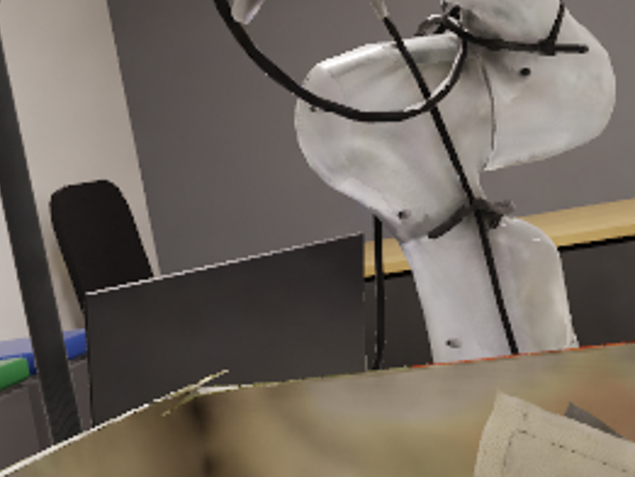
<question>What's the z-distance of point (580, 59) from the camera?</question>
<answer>About 876 millimetres.</answer>
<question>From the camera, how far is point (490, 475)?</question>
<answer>About 254 millimetres.</answer>
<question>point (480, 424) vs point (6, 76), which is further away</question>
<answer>Point (6, 76) is more distant.</answer>
